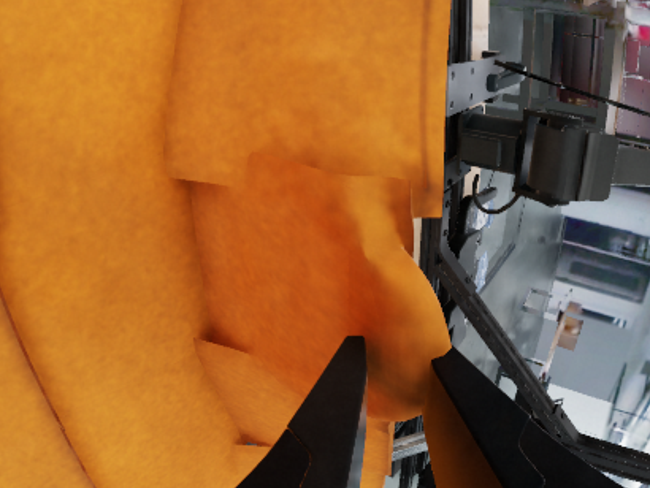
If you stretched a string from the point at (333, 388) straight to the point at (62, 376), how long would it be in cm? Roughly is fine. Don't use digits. Nine centimetres
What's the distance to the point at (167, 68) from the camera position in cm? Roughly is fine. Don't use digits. Twelve centimetres
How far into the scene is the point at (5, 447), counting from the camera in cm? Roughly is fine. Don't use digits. Ten centimetres
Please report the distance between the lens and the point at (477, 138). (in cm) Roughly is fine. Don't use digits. Forty-one centimetres
